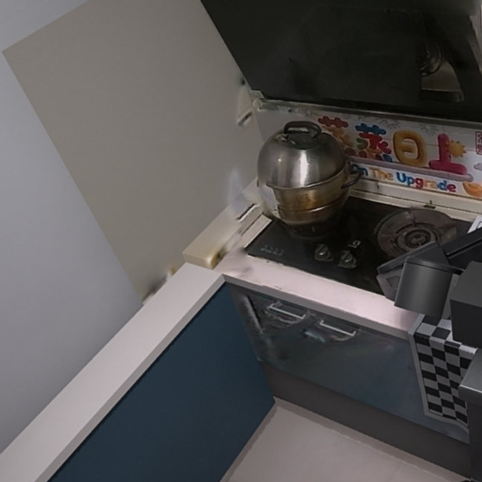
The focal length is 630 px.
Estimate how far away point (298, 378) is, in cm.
243.5
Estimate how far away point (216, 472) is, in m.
2.44
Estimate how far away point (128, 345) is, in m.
2.00
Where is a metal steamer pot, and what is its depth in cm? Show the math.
Position in the image: (292, 178)
Edges: (272, 134), (335, 217)
Apparent span = √((335 − 272)² + (217 − 134)²) = 104 px
Actual span ≈ 35.4 cm
Distance from the camera = focal length × actual span / apparent span = 630 × 35.4 / 104 = 214.4 cm
